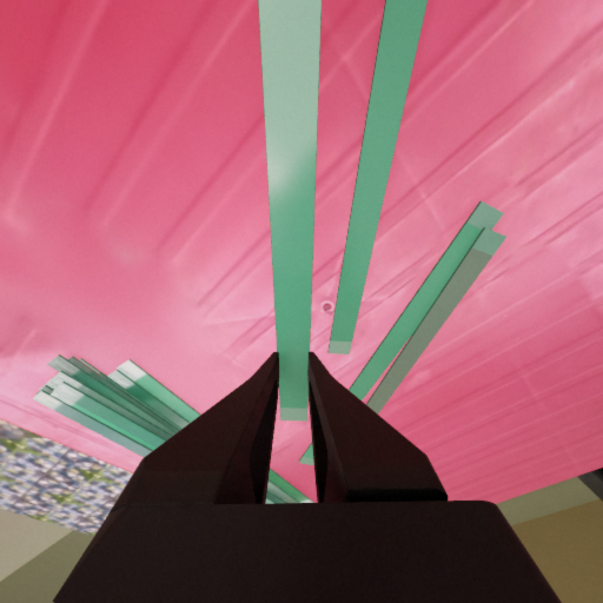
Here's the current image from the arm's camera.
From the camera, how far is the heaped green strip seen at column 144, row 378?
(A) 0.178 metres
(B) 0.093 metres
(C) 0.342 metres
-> A
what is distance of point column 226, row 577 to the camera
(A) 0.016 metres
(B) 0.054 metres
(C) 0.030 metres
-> C
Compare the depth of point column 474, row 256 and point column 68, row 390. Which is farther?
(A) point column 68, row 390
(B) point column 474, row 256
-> A
